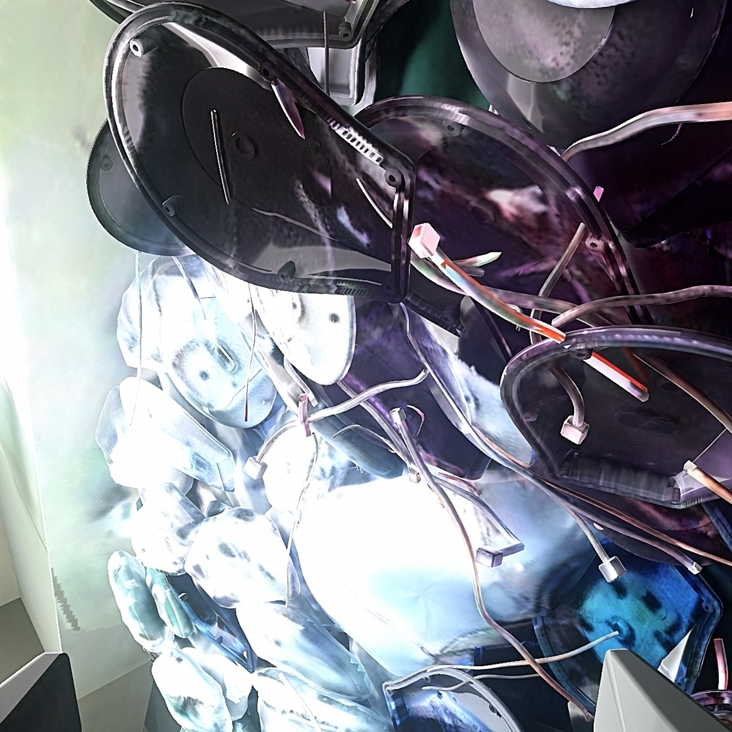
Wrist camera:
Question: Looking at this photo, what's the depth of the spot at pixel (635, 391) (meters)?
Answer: The camera is 0.262 m from the spot at pixel (635, 391).

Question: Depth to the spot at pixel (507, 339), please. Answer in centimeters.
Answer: It's 29.8 cm away.

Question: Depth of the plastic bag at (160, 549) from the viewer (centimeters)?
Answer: It's about 62.7 cm away.

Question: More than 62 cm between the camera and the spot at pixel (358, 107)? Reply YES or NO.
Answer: NO

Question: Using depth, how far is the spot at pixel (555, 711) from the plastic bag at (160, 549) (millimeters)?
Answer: roughly 299 mm

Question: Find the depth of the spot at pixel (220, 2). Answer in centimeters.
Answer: Roughly 32.3 cm from the viewpoint.

